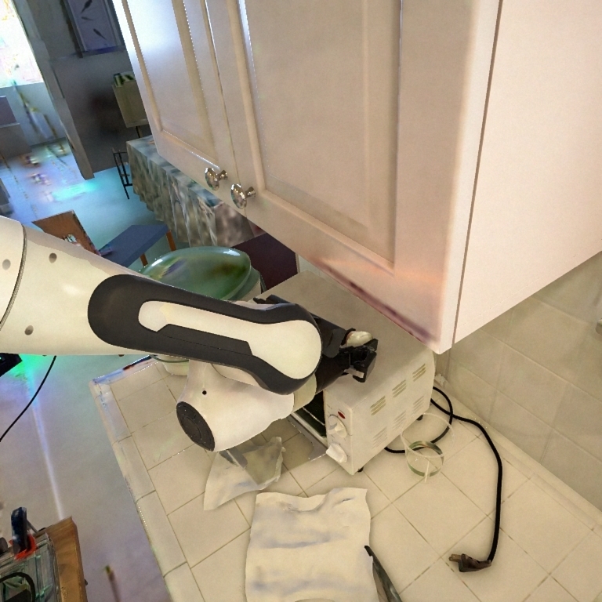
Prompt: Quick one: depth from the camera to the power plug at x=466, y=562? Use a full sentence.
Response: Seen from the camera, the power plug at x=466, y=562 lies at a depth of 0.682 m.

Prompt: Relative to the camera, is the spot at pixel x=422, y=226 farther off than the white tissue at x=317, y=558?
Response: no

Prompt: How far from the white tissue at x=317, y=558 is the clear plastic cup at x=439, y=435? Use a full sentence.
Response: The estimated distance from the white tissue at x=317, y=558 to the clear plastic cup at x=439, y=435 is 0.290 m.

